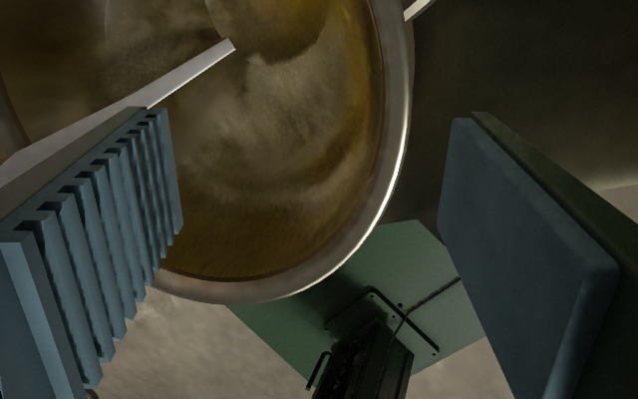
<question>How far does the camera sit from the surface at (355,64)?</question>
<answer>205 millimetres</answer>
<question>Looking from the camera, how much further away is the surface at (224,158) than the surface at (249,19)?</question>
<answer>39 millimetres</answer>
<question>Could you check if the surface at (272,264) is closer to the camera than 93 millimetres? Write 1 for yes and 0 for no.</question>
<answer>0</answer>
<question>From the viewpoint of this shot, is the surface at (256,45) under 300 millimetres away? Write 1 for yes and 0 for no.</question>
<answer>1</answer>
